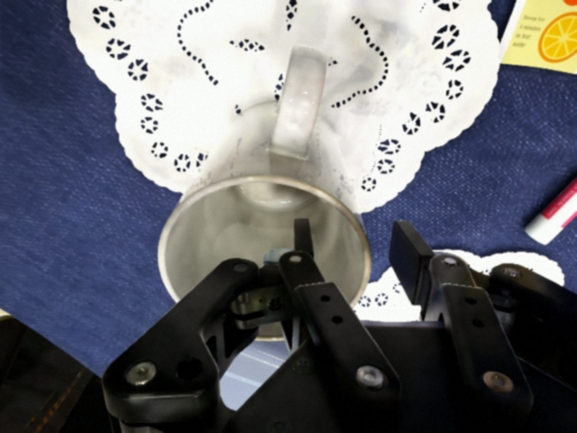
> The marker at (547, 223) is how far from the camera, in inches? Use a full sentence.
The distance between the lens and the marker at (547, 223) is 10.3 inches.
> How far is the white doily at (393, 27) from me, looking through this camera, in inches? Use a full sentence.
Measured from the camera, the white doily at (393, 27) is 8.1 inches away.
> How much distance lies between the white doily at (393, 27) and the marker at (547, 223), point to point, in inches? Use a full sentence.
The white doily at (393, 27) and the marker at (547, 223) sit about 7.1 inches from each other.
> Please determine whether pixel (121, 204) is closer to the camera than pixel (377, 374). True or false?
False.
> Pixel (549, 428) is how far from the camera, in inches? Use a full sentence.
The range from the camera to pixel (549, 428) is 2.7 inches.
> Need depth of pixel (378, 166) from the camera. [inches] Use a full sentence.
The estimated depth of pixel (378, 166) from the camera is 10.2 inches.
